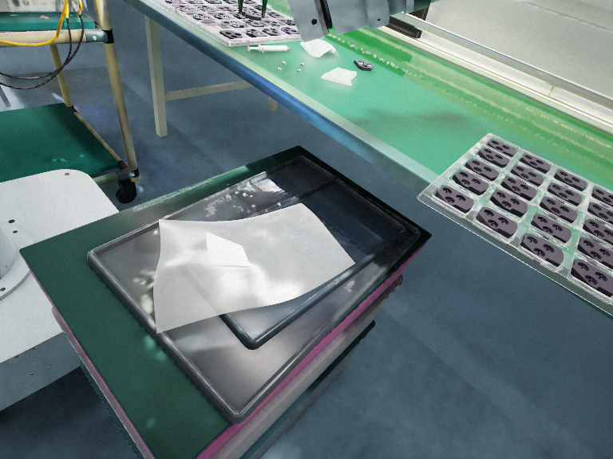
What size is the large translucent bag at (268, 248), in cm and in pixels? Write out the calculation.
True size ~ 27.8 cm
Edge pixels: (154, 277), (331, 233)
Size in the image = sqrt((331 - 154)**2 + (277 - 233)**2) = 182 px
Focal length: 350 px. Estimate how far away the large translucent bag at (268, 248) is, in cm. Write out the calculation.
Depth = focal length * true size / size in the image = 350 * 27.8 / 182 = 53.5 cm
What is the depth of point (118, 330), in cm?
42.2
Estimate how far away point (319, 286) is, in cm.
52.1
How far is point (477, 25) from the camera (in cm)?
97.0
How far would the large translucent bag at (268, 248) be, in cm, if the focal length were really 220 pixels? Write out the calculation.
Depth = focal length * true size / size in the image = 220 * 27.8 / 182 = 33.6 cm
